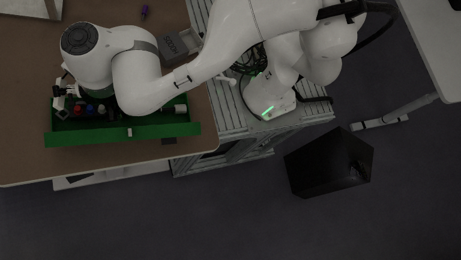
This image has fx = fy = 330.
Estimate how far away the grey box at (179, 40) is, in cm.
105.6
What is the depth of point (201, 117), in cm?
103.5
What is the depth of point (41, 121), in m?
0.886
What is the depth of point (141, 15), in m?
1.086
